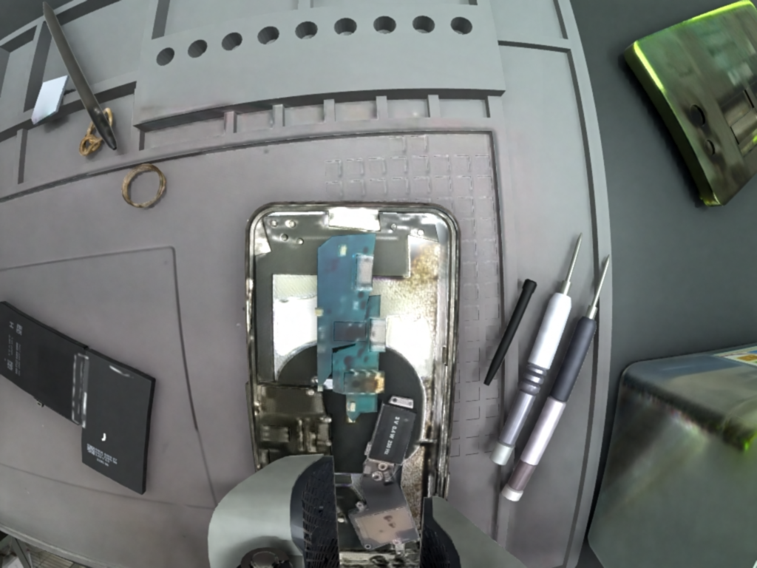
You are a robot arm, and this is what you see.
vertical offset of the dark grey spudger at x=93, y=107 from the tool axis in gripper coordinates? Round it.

The up/down offset of the dark grey spudger at x=93, y=107 from the tool axis, in the end effector's frame, is 13 centimetres up.

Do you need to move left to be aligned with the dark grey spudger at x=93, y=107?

yes

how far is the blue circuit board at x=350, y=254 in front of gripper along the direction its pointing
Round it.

2 centimetres.

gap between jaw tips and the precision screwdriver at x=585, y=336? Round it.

Something like 9 centimetres.

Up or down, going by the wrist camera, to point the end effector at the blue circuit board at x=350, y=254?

I'd say up.

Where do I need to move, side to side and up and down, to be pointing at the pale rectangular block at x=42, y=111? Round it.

14 centimetres to the left and 14 centimetres up to line up with the pale rectangular block at x=42, y=111.

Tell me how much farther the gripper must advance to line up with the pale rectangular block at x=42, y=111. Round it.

1 centimetre from the fingertips.

